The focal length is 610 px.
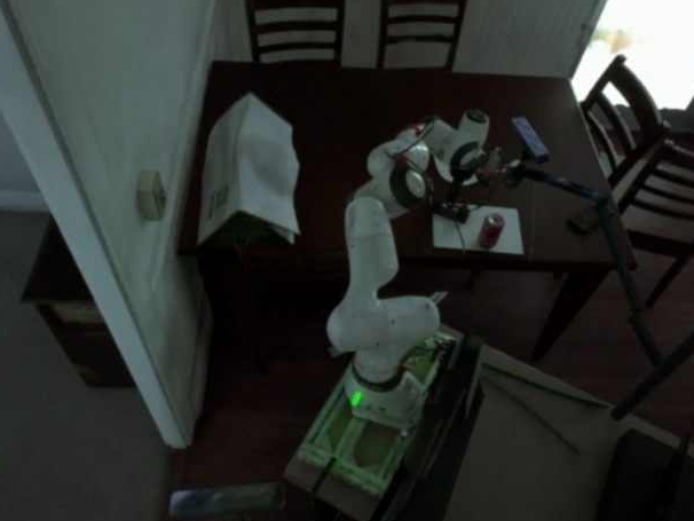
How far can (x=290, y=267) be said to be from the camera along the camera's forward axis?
1.879 meters

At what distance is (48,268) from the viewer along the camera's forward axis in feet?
6.496

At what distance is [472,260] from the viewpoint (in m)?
2.008

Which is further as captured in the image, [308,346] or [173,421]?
[308,346]

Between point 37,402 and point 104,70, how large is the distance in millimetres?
1632

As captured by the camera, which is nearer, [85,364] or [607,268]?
[607,268]

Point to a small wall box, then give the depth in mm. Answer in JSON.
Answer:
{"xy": [149, 208], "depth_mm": 1577}

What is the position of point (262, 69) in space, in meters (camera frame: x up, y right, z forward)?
(0.786, -0.347, 2.514)

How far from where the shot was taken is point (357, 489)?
1.523 meters

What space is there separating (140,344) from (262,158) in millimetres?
732

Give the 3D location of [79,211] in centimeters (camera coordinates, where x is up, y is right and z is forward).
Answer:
(9.7, -53.0, 120.4)

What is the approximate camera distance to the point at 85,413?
2373mm

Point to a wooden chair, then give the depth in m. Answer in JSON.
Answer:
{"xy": [313, 290], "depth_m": 2.052}

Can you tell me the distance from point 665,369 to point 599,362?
1316 mm

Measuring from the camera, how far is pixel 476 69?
3.296 metres

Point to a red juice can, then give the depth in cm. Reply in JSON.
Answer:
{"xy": [489, 239], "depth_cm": 197.3}

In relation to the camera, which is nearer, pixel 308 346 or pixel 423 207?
pixel 423 207

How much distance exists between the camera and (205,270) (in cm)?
209.0

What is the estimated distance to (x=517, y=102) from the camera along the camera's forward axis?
8.194 feet

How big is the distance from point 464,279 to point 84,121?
2070 millimetres
